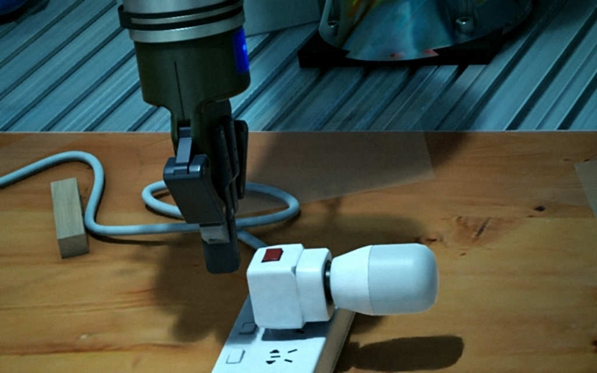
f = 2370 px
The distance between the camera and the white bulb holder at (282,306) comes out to 1.62 m.
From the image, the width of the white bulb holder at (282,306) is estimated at 0.05 m.
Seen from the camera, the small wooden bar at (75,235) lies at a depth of 1.89 m.
